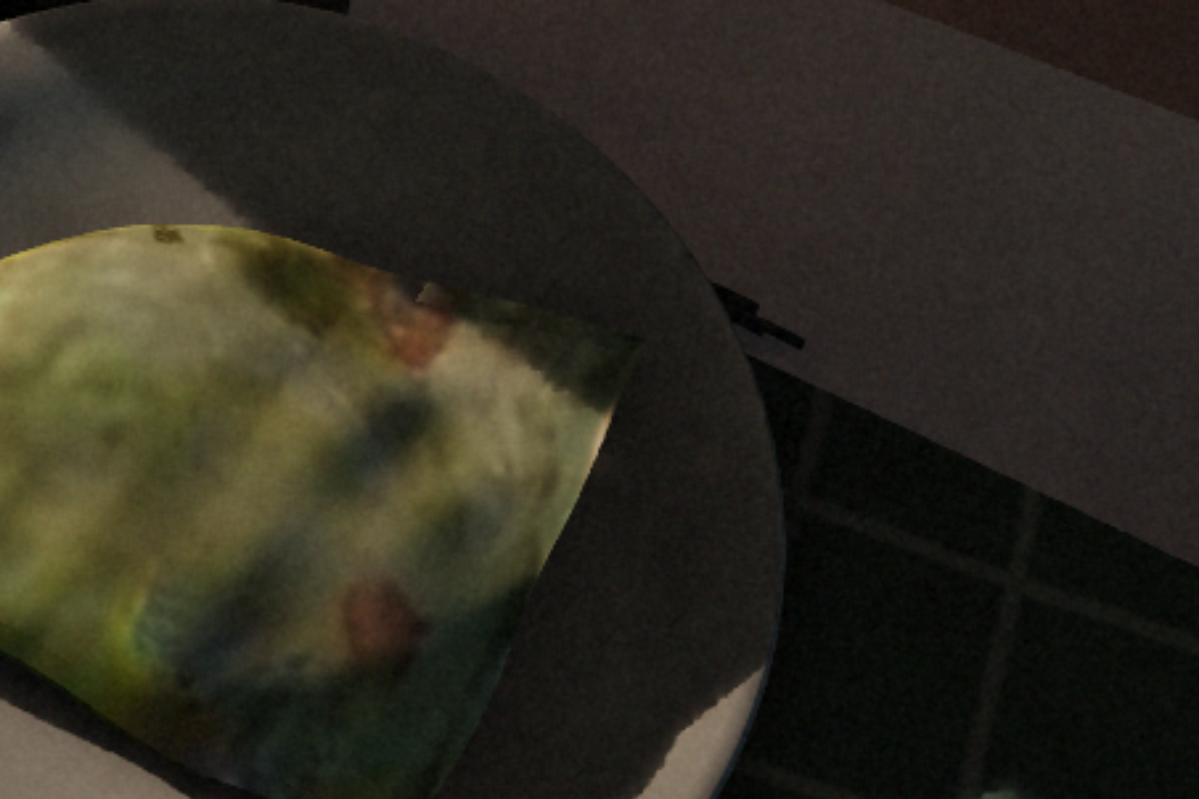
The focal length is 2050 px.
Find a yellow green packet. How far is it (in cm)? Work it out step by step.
Location: (215, 504)
Opposite edges: (80, 703), (282, 238)
Size in pixels = √((282 - 80)² + (703 - 238)²) = 507 px
Physical size ≈ 8.3 cm
Distance = focal length × physical size / size in pixels = 2050 × 8.3 / 507 = 33.6 cm
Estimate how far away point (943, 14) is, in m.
1.224
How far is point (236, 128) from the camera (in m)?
0.357
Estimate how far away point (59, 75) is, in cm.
35.3
